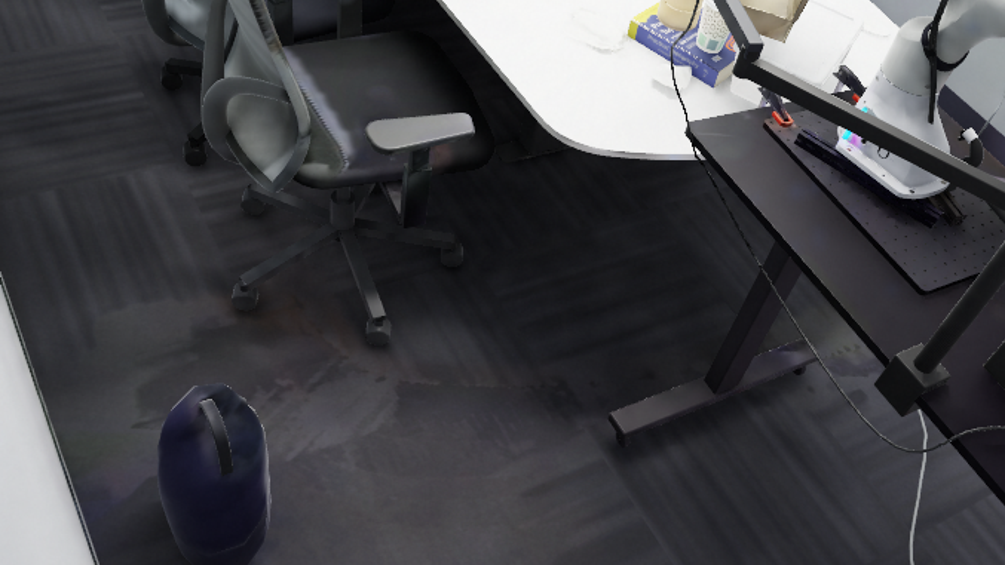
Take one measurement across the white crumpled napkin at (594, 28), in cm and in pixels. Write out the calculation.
Physical size ≈ 13.2 cm
Edge pixels: (573, 20), (627, 41)
Size in pixels = √((627 − 573)² + (41 − 20)²) = 58 px
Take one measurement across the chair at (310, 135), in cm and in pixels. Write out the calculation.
Physical size ≈ 61.9 cm
Edge pixels: (206, 137), (492, 134)
Size in pixels = √((492 − 206)² + (137 − 134)²) = 286 px
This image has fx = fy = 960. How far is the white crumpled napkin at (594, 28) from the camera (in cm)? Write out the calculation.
Depth = focal length × physical size ÷ size in pixels = 960 × 13.2 ÷ 58 = 218.5 cm
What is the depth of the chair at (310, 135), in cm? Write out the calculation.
Depth = focal length × physical size ÷ size in pixels = 960 × 61.9 ÷ 286 = 207.8 cm
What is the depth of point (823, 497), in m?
2.390
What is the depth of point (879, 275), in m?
1.604
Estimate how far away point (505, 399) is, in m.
2.389
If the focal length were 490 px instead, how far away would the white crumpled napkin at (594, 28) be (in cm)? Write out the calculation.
Depth = focal length × physical size ÷ size in pixels = 490 × 13.2 ÷ 58 = 111.5 cm
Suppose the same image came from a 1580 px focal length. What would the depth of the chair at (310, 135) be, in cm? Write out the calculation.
Depth = focal length × physical size ÷ size in pixels = 1580 × 61.9 ÷ 286 = 342.0 cm
